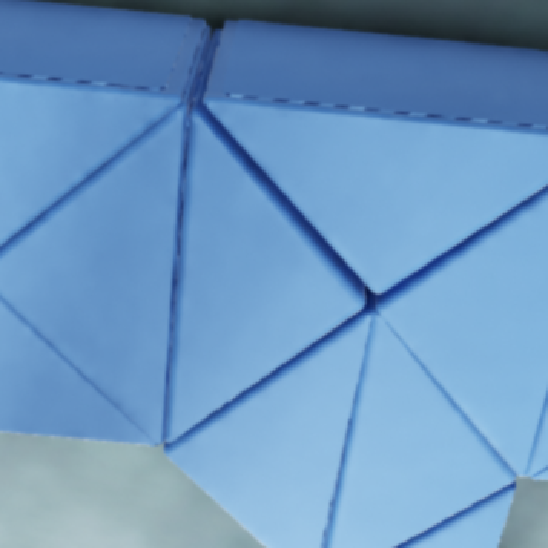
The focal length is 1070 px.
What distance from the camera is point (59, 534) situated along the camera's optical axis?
161 millimetres

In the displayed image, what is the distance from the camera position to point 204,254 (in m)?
0.087

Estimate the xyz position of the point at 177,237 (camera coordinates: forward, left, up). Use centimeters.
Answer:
(8.7, 0.8, 0.3)

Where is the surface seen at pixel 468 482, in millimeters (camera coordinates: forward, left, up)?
(98, -18, -19)

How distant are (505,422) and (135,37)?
0.047m

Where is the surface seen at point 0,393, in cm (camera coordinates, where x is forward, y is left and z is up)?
(9.4, 2.4, -1.1)

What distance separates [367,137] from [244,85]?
0.035 ft

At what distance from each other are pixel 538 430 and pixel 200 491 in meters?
0.069

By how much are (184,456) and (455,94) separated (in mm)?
40

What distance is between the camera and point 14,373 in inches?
3.67

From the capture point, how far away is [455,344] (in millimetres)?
90

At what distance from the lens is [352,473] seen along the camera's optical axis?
0.098m

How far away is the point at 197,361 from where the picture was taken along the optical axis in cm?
9.2

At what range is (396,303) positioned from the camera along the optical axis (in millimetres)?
89

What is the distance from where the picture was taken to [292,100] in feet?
0.269

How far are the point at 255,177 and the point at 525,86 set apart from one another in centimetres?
2.5

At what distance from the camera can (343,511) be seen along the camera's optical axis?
3.93 inches
